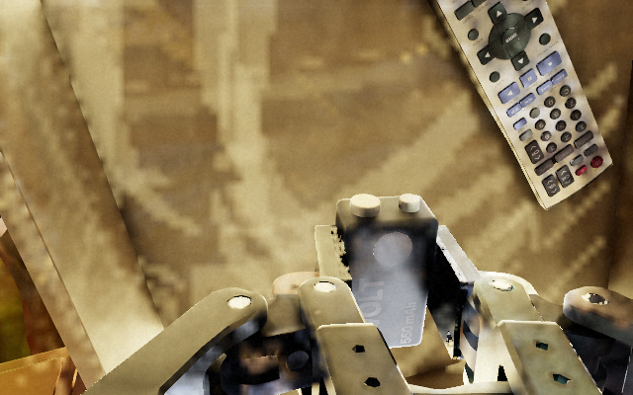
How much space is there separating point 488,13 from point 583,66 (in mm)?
83

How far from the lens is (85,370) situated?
21.4 cm

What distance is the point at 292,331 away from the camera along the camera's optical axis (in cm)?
11.8

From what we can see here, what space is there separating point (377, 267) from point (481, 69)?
0.599 feet

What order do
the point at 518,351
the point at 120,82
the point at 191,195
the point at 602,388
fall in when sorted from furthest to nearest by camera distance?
the point at 191,195 → the point at 120,82 → the point at 602,388 → the point at 518,351

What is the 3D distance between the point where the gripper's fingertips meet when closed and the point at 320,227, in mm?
21

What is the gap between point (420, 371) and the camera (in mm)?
415

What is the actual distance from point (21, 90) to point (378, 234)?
14.1 centimetres

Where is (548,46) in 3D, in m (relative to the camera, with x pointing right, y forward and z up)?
(0.124, 0.304, 0.081)

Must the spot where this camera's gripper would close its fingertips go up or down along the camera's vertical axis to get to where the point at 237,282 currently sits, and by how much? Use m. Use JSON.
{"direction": "down", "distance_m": 0.034}

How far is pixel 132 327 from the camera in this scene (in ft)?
0.900

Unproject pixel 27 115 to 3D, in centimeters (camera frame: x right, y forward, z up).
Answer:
(-10.3, 20.3, 2.9)

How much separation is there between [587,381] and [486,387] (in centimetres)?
1.7

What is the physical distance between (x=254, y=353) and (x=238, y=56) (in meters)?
0.202

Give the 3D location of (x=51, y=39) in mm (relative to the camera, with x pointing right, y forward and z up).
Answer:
(-122, 261, 73)

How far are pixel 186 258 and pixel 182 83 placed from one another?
0.340ft

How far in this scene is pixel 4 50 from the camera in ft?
0.644

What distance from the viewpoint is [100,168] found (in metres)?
0.291

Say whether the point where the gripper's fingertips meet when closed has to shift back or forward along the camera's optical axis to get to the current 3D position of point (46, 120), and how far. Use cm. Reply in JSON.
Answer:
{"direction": "forward", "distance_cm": 5.1}

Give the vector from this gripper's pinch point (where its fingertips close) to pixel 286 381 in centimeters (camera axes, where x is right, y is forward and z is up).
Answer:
(-2.6, -5.1, -2.1)

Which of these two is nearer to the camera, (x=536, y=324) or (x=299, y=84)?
(x=536, y=324)

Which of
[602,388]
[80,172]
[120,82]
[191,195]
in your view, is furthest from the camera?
[191,195]

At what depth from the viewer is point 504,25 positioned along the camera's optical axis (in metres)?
0.292

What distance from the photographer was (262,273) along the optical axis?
1.141 ft

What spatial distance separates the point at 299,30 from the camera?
0.288m

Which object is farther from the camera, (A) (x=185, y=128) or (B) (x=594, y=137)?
(B) (x=594, y=137)

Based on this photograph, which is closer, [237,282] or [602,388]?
[602,388]
